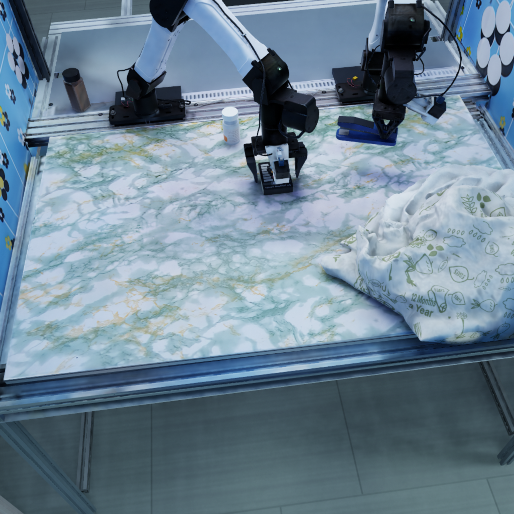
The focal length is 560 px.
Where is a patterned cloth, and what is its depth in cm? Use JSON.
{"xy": [466, 242], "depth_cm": 102.5}
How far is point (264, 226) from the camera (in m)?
1.24
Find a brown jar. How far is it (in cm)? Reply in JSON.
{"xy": [79, 101], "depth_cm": 149.6}
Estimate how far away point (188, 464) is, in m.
1.68
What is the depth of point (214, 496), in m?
1.62
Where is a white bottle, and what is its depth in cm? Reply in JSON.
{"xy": [229, 132], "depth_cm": 139.0}
